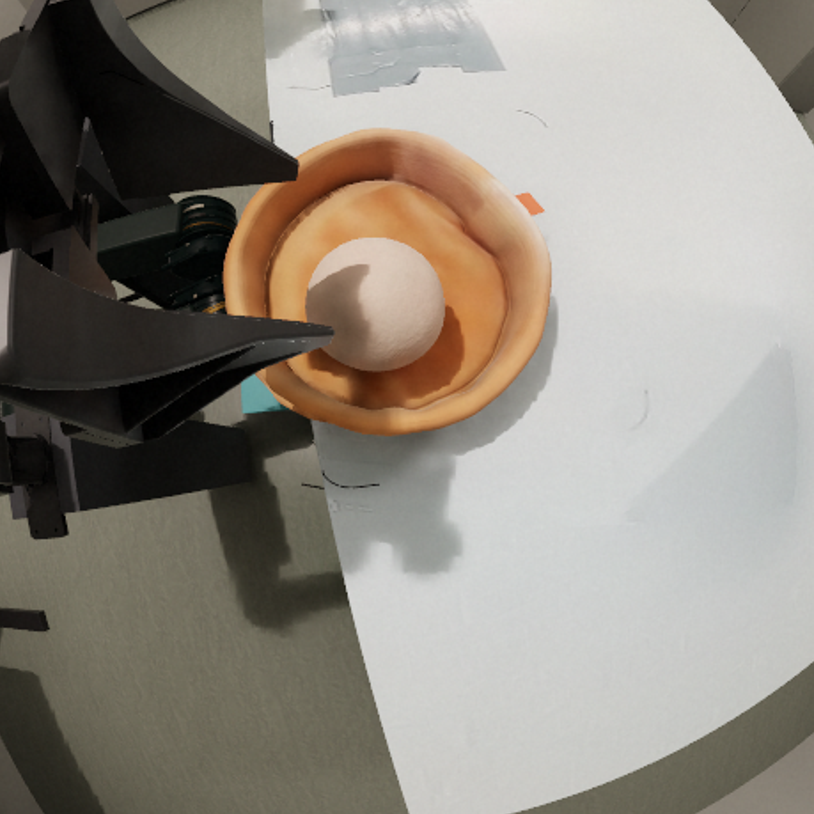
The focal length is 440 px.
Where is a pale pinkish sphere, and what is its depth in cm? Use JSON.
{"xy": [380, 288], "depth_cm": 23.0}
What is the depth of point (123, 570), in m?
1.057
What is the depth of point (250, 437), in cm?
110.3
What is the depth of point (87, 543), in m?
1.066
